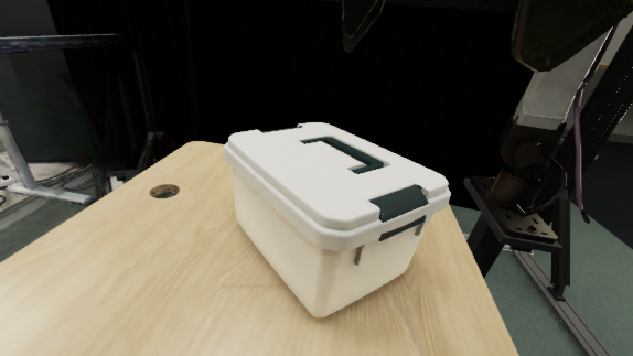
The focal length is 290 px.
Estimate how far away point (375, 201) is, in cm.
25.8
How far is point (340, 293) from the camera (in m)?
0.30
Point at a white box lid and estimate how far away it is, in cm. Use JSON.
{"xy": [344, 176], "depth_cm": 29.4}
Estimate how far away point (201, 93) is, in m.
1.59
